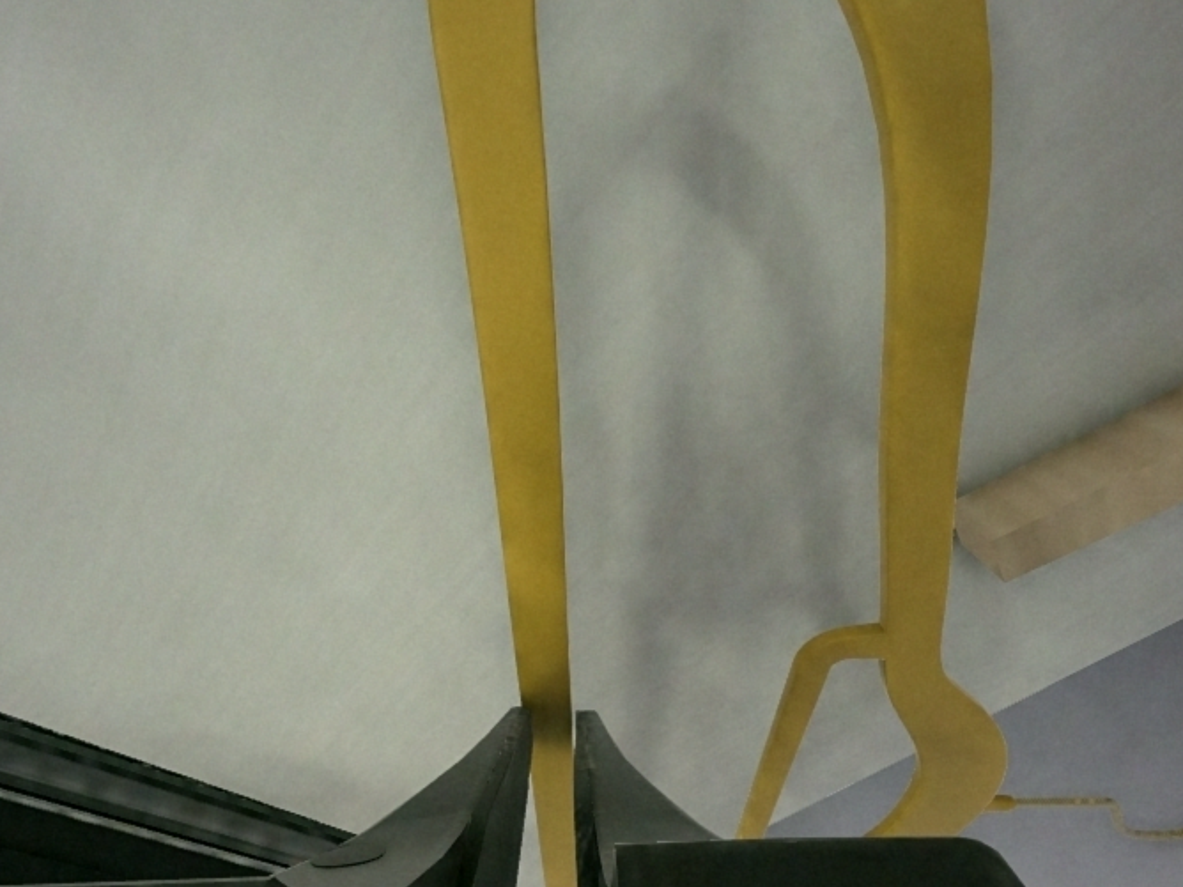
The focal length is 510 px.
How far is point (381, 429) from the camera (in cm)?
13.8
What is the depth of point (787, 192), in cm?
11.3
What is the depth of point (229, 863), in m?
0.249
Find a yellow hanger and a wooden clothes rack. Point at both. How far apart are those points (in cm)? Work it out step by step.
Yellow hanger: pixel (930, 294), depth ≈ 7.2 cm
Wooden clothes rack: pixel (1097, 464), depth ≈ 13.9 cm
Gap in the image plane ≈ 9.3 cm
Depth gap = 13.9 - 7.2 = 6.7 cm
Total distance = √(gap in the image plane² + depth gap²) = √(9.3² + 6.7²) = 11.5 cm
